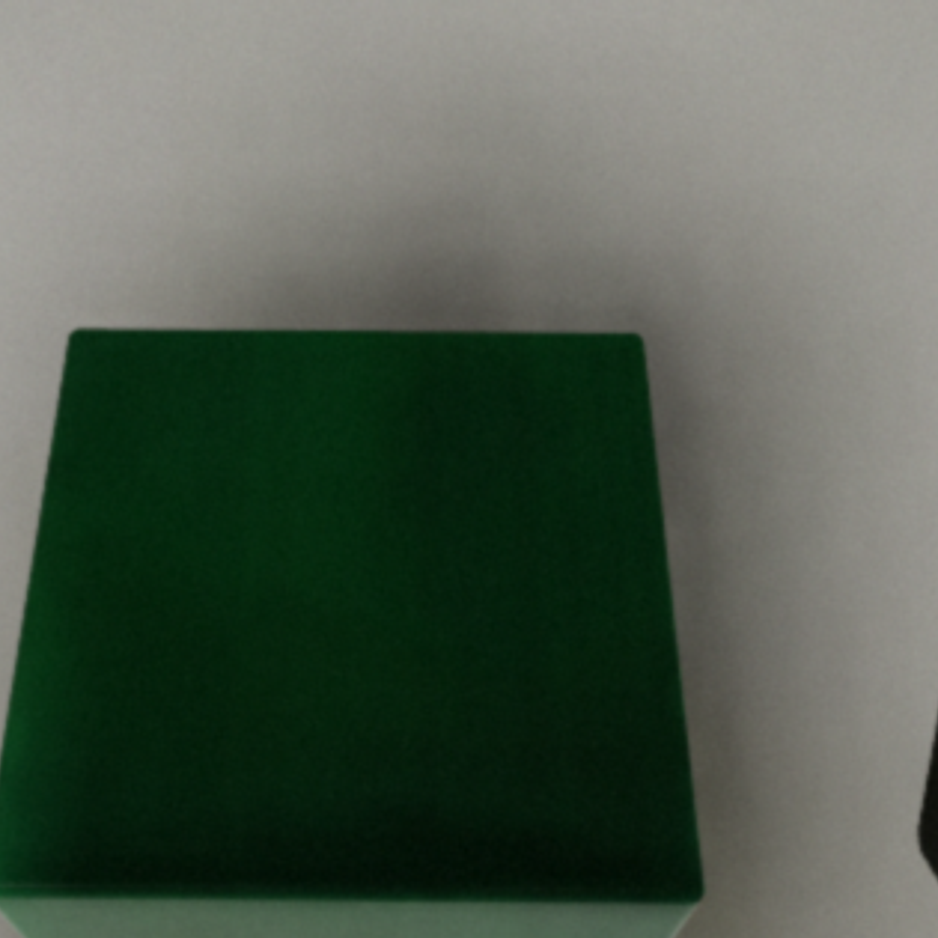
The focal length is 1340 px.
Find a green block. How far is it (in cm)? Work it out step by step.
Pixel: (436, 558)
Edge pixels: (11, 681), (681, 686)
Size in the image = √((681 - 11)² + (686 - 681)²) = 670 px
Physical size ≈ 4.9 cm
Distance from the camera = focal length × physical size / size in the image = 1340 × 4.9 / 670 = 9.8 cm
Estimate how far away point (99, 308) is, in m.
0.25
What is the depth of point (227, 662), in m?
0.10
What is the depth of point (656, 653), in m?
0.10
